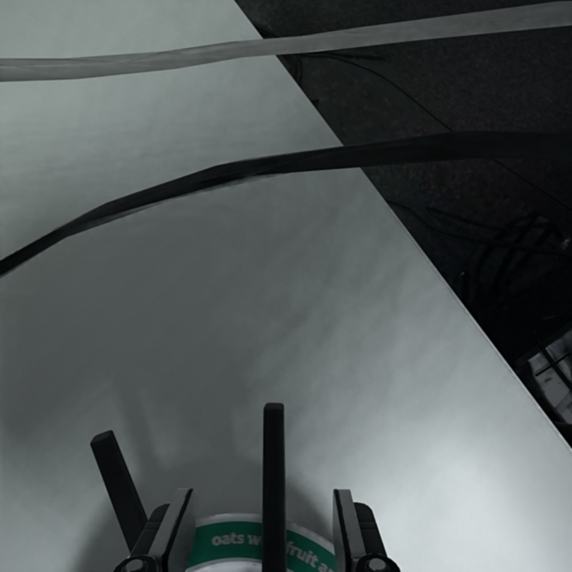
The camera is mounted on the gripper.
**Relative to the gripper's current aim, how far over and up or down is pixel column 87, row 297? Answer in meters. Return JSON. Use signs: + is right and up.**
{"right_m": -0.128, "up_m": 0.073}

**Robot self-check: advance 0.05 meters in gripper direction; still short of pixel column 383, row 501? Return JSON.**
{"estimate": true}

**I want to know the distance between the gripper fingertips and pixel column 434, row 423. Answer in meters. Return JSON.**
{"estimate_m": 0.135}

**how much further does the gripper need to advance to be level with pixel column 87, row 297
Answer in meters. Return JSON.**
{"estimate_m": 0.116}

